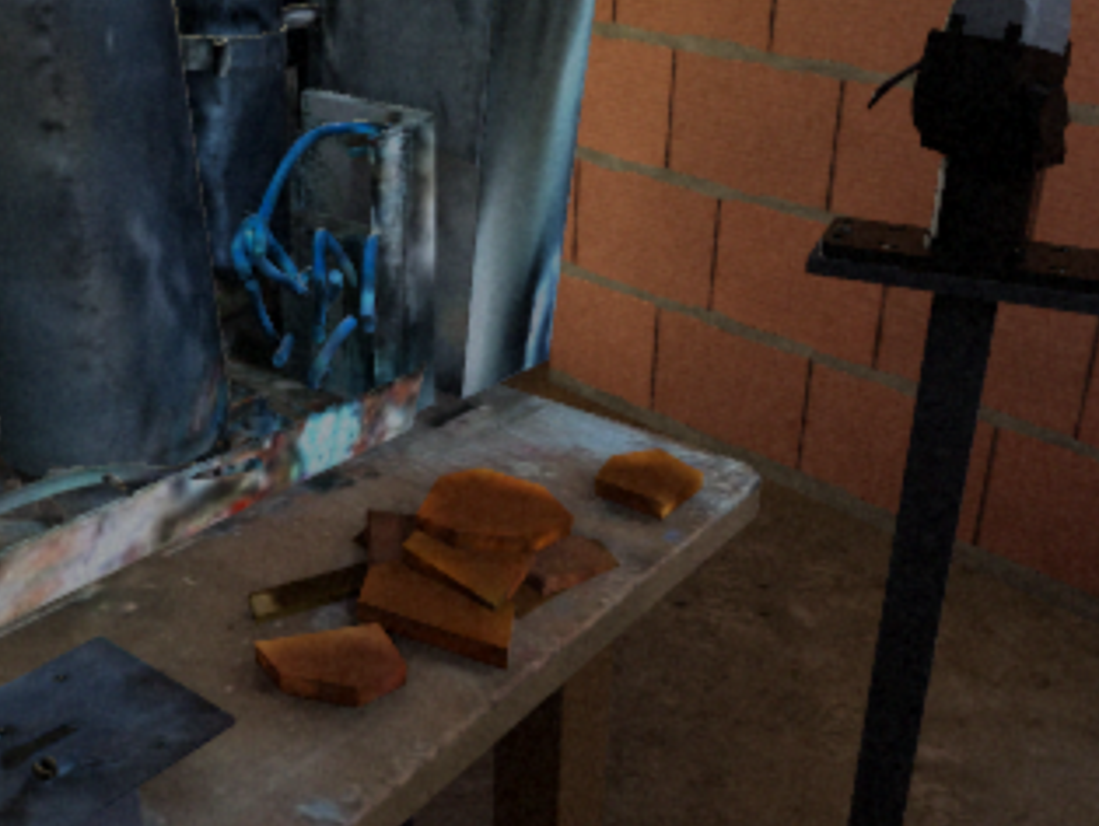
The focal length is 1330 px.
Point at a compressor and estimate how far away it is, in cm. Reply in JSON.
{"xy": [75, 43], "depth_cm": 51.0}
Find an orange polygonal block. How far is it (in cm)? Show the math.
Position in the image: (624, 484)
Edge pixels: (606, 464), (692, 496)
Apparent size = sqrt((692 - 606)^2 + (496 - 464)^2) = 92 px
Physical size: about 4.3 cm
Depth = focal length * physical size / apparent size = 1330 * 4.3 / 92 = 62.2 cm
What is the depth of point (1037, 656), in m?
1.69
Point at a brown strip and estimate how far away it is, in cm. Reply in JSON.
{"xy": [337, 586], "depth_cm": 53.9}
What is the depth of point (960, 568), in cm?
187.0
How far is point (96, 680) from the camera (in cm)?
42.5
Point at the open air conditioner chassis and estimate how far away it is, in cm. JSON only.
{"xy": [5, 519], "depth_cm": 54.8}
